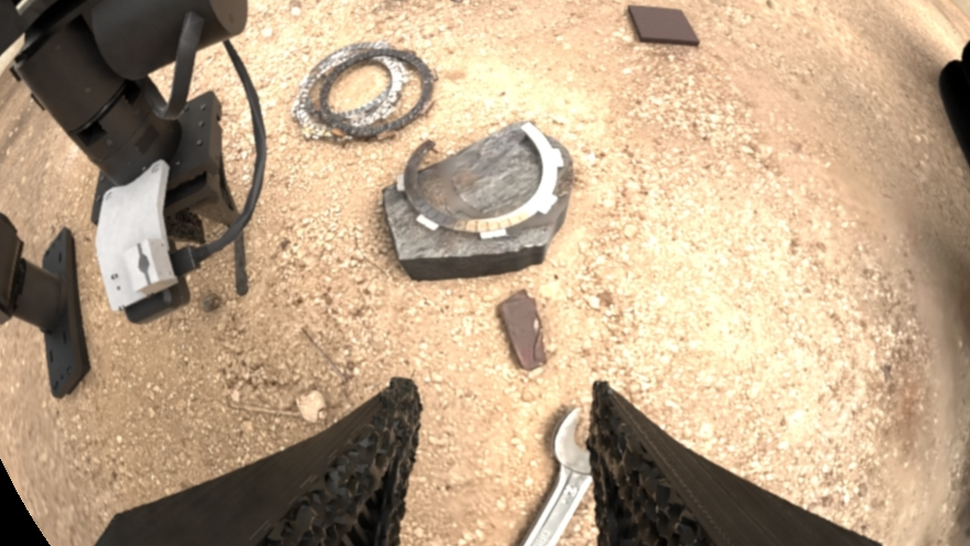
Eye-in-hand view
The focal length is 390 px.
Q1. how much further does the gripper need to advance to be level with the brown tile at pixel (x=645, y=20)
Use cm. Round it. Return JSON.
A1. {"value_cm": 38}

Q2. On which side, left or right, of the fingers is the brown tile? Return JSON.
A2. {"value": "right"}

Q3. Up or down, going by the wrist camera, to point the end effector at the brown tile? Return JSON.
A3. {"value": "up"}

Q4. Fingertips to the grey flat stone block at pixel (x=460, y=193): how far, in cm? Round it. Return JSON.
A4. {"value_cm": 19}

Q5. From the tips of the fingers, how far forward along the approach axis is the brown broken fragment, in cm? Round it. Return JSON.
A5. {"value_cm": 15}

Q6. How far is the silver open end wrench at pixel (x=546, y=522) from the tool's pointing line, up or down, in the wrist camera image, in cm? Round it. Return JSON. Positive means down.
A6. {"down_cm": 16}

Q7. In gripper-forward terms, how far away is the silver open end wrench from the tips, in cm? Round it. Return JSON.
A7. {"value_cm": 5}

